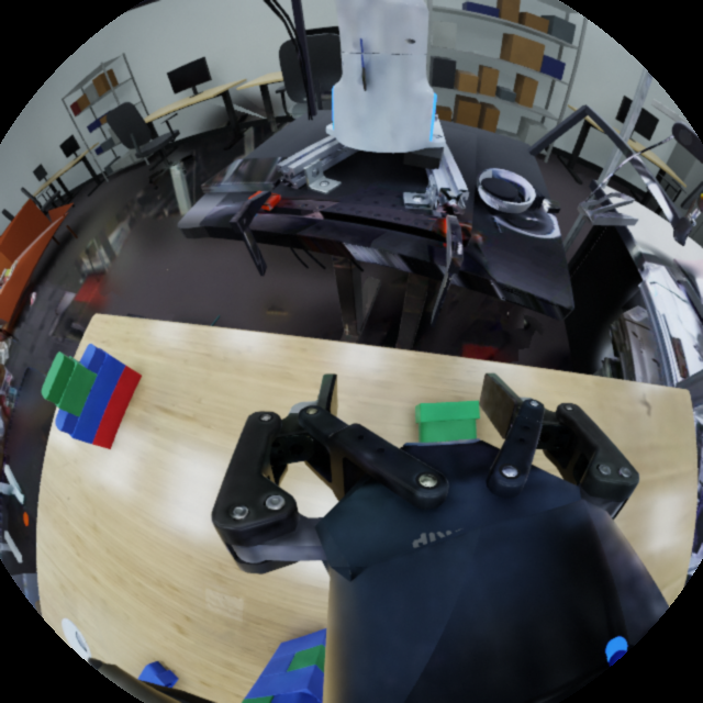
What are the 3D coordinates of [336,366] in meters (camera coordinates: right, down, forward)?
(-0.017, 0.017, 0.327)

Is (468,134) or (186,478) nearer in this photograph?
(186,478)

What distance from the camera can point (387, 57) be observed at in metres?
0.19

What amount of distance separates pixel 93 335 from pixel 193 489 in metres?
0.39

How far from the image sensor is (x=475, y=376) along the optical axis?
0.31m

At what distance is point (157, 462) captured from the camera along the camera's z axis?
0.28 metres

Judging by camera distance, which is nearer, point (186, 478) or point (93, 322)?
point (186, 478)

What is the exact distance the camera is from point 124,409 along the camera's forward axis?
311 millimetres

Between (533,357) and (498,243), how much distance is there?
1.05 metres

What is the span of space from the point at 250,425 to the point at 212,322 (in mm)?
1408

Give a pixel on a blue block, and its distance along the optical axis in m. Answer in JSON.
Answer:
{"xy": [101, 394], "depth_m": 0.267}

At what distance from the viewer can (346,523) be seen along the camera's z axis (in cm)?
6.3

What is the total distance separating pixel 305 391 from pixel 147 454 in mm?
237

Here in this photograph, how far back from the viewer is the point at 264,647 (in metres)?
0.18

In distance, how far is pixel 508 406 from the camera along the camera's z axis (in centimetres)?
12.3

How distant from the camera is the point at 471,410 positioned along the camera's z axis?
0.858 ft

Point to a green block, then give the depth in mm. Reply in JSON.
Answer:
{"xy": [58, 383], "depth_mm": 199}

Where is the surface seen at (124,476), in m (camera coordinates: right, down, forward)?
(-0.313, 0.172, 0.272)

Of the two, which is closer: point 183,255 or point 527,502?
point 527,502
